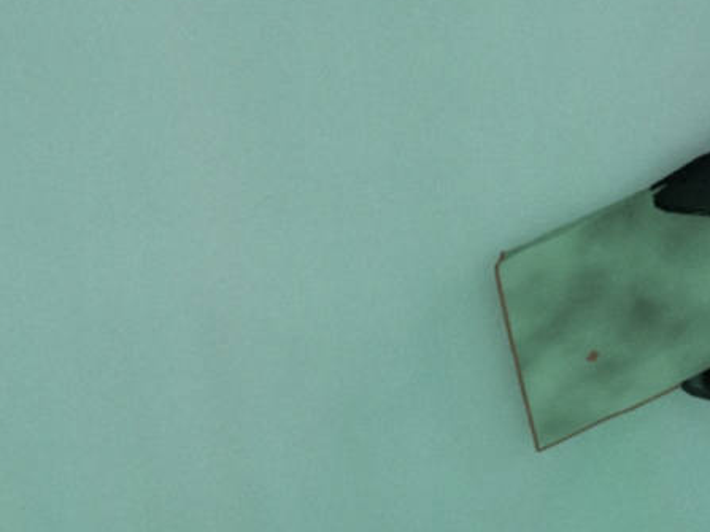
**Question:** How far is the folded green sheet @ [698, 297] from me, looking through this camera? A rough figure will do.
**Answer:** approximately 12 inches

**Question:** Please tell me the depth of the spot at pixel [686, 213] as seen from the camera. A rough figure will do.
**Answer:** approximately 11 inches

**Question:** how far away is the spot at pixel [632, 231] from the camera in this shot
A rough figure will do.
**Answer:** approximately 11 inches

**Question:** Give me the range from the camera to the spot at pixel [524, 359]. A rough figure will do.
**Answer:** approximately 12 inches

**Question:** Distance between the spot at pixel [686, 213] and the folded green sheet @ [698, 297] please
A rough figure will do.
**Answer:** approximately 1 inch

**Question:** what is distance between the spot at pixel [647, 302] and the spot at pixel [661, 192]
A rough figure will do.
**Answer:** approximately 1 inch

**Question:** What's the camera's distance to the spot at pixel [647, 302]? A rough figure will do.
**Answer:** approximately 12 inches

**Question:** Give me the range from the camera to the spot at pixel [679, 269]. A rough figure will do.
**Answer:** approximately 12 inches

